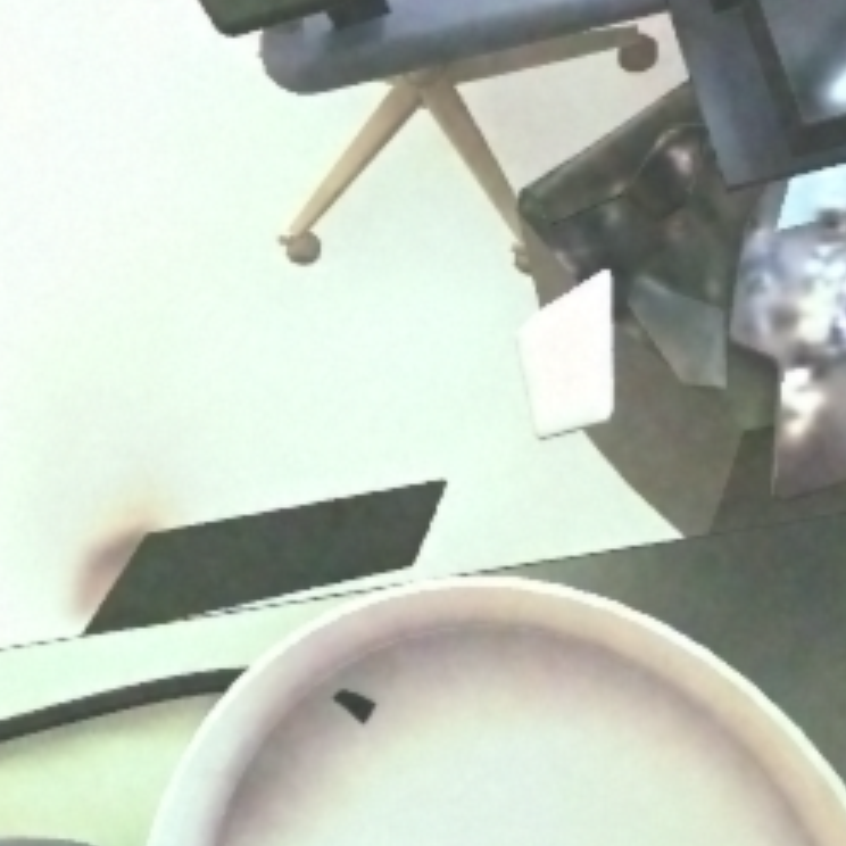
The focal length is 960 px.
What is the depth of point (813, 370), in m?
0.704
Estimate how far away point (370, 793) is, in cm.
35.0
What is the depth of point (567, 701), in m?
0.337
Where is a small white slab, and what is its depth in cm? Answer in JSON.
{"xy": [571, 329], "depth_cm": 36.8}
